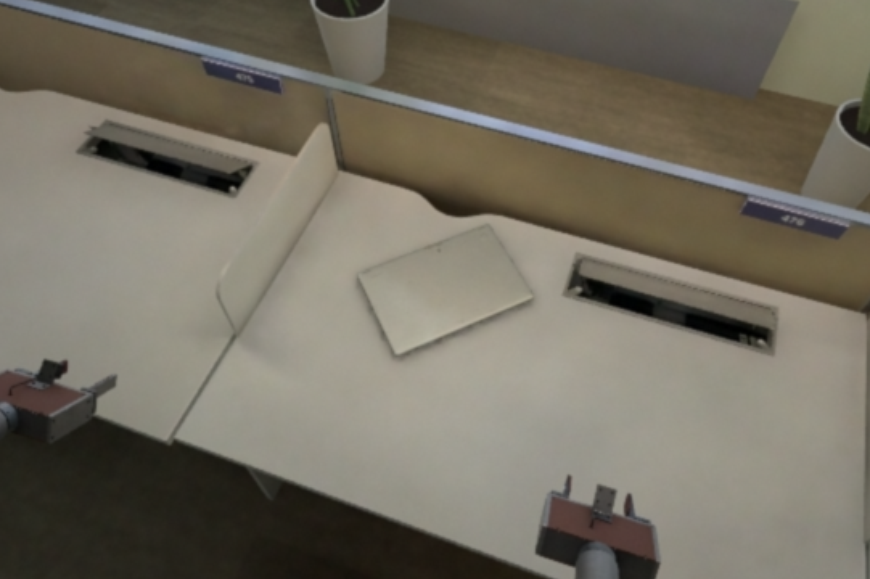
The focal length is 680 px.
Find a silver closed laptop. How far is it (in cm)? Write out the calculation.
Pixel: (410, 291)
Opposite edges: (376, 315), (511, 258)
Apparent span = sqrt((511 - 376)**2 + (315 - 258)**2) = 147 px
Physical span ~ 36.2 cm
Depth = focal length * physical span / apparent span = 680 * 36.2 / 147 = 167.5 cm
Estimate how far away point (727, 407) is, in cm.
150.1
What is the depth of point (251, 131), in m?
1.921
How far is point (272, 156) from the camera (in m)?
1.904
